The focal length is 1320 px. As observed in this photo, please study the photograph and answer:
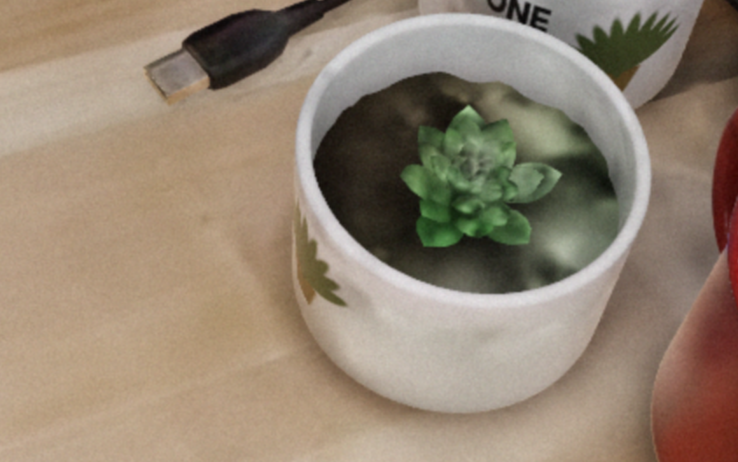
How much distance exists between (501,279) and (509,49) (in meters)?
0.059

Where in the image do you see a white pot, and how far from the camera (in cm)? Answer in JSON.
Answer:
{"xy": [523, 182], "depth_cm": 30.1}

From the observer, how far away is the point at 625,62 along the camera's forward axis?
347mm

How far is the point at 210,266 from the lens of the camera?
1.107 feet

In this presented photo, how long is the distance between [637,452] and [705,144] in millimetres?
100

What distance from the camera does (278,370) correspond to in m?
0.323

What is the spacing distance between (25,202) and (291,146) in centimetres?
6.8

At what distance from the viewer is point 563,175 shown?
1.034 ft

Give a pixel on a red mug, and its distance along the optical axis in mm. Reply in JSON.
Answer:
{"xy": [719, 391], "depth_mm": 269}

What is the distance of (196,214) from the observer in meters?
0.345

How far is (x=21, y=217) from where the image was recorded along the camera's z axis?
341 mm

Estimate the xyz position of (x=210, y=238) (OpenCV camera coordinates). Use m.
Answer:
(-0.040, 0.002, 0.342)

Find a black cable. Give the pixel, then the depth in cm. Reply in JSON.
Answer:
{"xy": [219, 55], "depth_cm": 36.2}

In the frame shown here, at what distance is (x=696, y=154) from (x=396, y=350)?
12.3 cm

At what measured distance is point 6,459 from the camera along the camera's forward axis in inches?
12.07

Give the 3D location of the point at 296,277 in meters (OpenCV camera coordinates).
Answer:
(-0.017, 0.011, 0.322)

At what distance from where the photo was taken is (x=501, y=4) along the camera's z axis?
0.336 m
